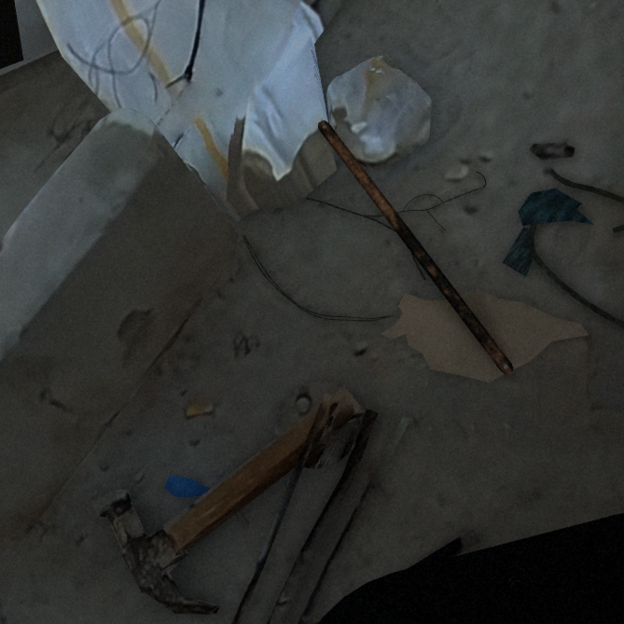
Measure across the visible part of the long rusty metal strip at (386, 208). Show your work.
Physical size ≈ 30.8 cm
Endpoints: (320, 121), (510, 372)
Apparent size = √((510 − 320)² + (372 − 121)²) = 315 px
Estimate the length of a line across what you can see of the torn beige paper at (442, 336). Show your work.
Physical size ≈ 11.6 cm
Endpoints: (398, 305), (498, 376)
Apparent size = √((498 − 398)² + (376 − 305)²) = 123 px
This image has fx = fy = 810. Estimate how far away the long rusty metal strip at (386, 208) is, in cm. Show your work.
Distance = focal length × physical size / apparent size = 810 × 30.8 / 315 = 79.2 cm
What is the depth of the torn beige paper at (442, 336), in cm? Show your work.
Distance = focal length × physical size / apparent size = 810 × 11.6 / 123 = 76.4 cm
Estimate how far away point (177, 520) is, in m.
0.708
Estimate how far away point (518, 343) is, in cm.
73.6
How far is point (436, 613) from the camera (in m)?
0.368
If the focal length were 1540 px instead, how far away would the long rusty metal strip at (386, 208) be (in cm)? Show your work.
Distance = focal length × physical size / apparent size = 1540 × 30.8 / 315 = 150.6 cm
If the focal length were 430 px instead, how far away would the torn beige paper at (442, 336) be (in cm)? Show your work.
Distance = focal length × physical size / apparent size = 430 × 11.6 / 123 = 40.6 cm
